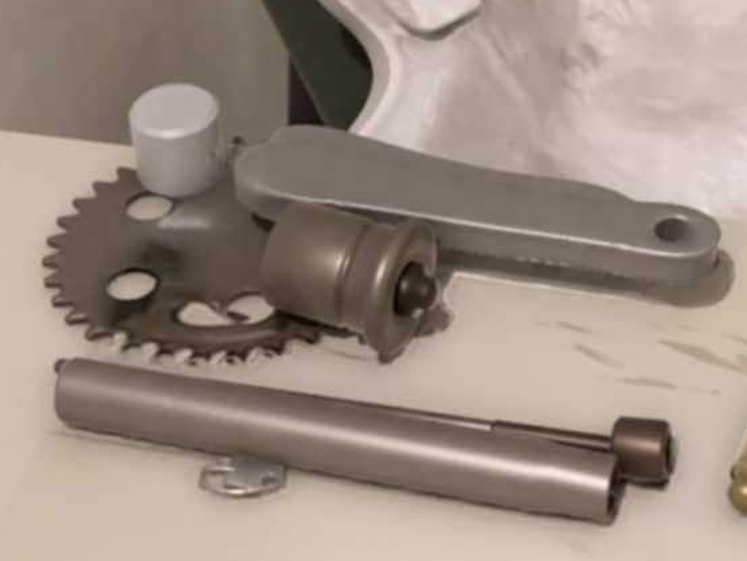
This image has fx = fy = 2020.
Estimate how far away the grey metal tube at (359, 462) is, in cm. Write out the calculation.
Real span ≈ 18.7 cm
Edge pixels: (53, 408), (613, 507)
Span in pixels = √((613 − 53)² + (507 − 408)²) = 569 px
Distance from the camera = focal length × real span ÷ span in pixels = 2020 × 18.7 ÷ 569 = 66.4 cm
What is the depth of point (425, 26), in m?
0.864
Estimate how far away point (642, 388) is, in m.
0.686
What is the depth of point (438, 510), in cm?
64.0
